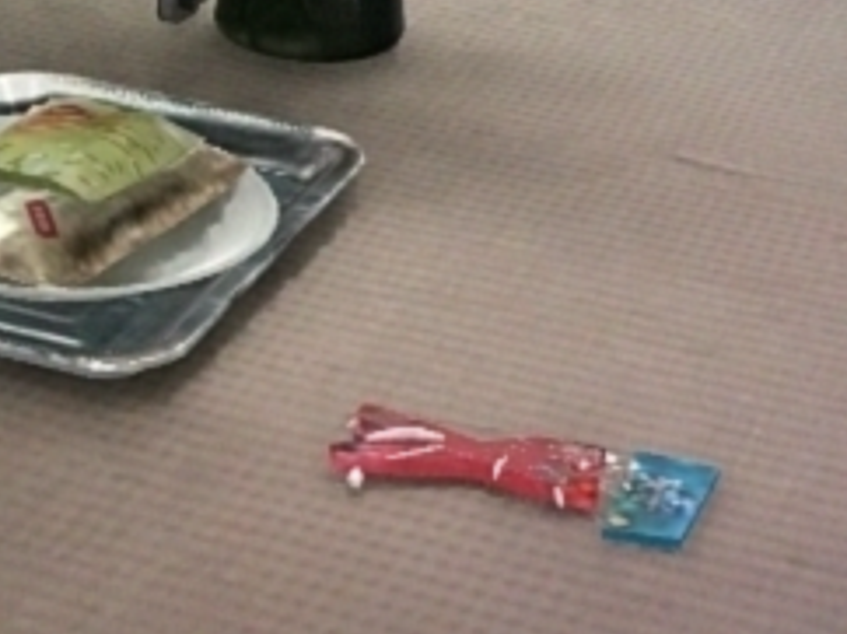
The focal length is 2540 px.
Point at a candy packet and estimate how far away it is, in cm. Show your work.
Location: (600, 499)
Endpoints: (329, 440), (699, 509)
Size in pixels = sqrt((699 - 329)^2 + (509 - 440)^2) = 376 px
True size: about 12.8 cm
Depth = focal length * true size / size in pixels = 2540 * 12.8 / 376 = 86.5 cm
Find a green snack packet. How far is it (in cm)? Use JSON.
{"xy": [120, 152], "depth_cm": 100.0}
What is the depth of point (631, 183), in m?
1.14
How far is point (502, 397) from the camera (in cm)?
94.0
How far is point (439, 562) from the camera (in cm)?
82.8
